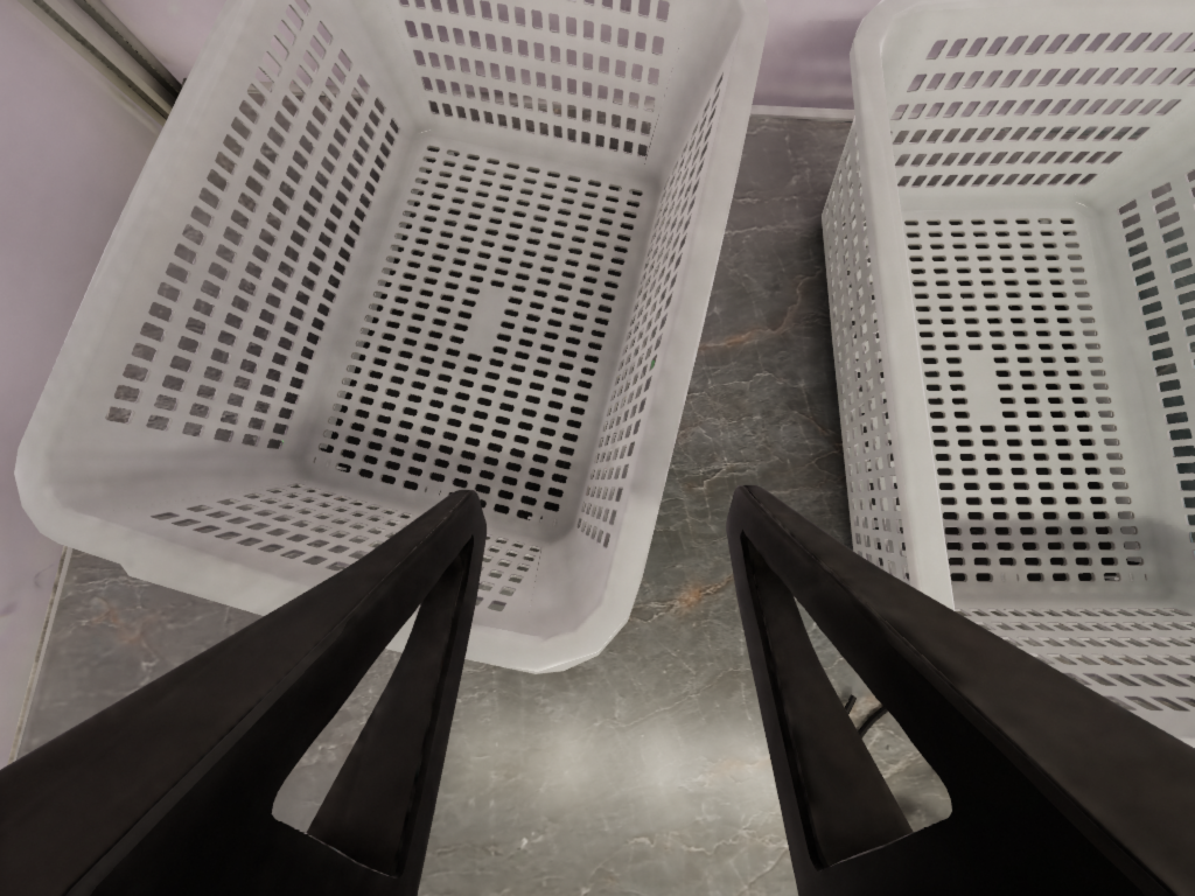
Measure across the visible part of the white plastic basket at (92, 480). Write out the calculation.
True span ≈ 26.7 cm
Edge pixels: (119, 218), (697, 349)
Apparent span = √((697 - 119)² + (349 - 218)²) = 593 px
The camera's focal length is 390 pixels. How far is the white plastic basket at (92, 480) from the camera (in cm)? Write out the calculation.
Distance = focal length · true span / apparent span = 390 · 26.7 / 593 = 17.6 cm
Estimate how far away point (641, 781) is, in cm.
23.6
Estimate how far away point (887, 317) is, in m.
0.17
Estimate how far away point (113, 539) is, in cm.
15.6
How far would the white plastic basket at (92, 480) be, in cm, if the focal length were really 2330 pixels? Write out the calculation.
Distance = focal length · true span / apparent span = 2330 · 26.7 / 593 = 104.9 cm
